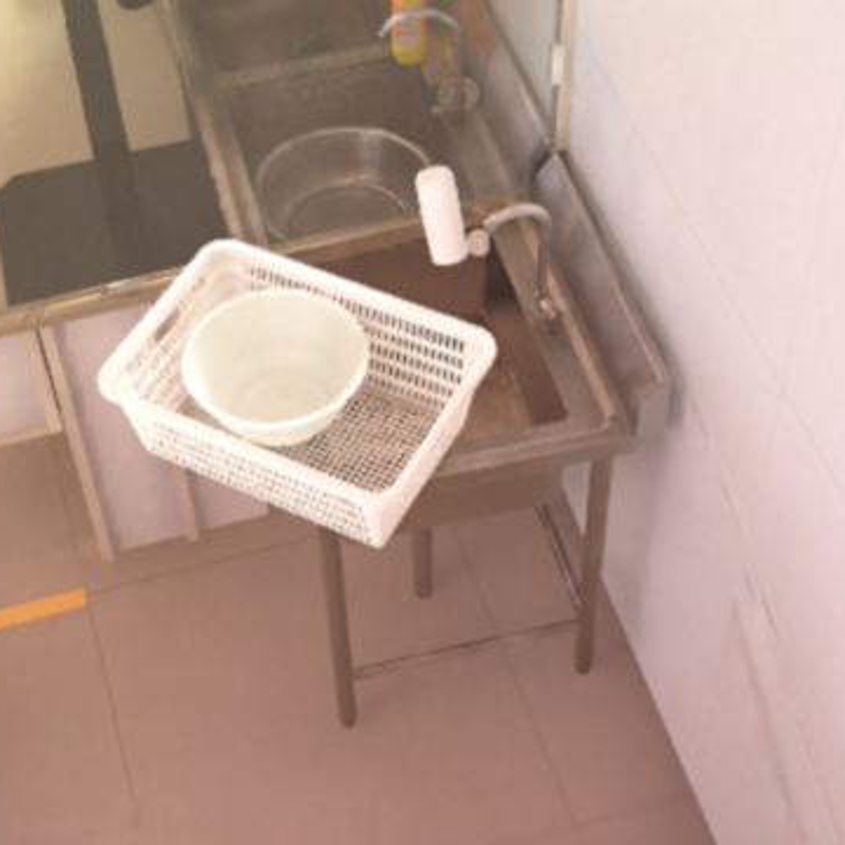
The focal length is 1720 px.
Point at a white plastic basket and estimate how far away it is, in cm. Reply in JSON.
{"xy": [390, 510], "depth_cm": 265.9}
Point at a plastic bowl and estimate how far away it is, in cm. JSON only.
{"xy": [303, 355], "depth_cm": 296.9}
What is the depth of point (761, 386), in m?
2.457
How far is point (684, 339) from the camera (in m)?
2.744
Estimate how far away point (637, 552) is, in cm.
329.6
